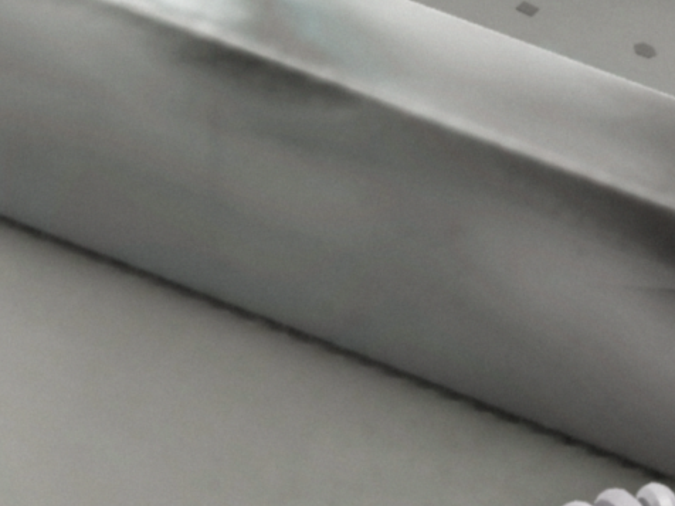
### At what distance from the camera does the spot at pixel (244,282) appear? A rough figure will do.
0.36 m, roughly.

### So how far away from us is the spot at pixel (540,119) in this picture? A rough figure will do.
0.33 m, roughly.

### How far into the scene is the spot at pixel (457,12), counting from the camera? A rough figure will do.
Around 0.43 m.

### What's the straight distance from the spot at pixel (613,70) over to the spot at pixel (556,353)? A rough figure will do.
approx 0.09 m

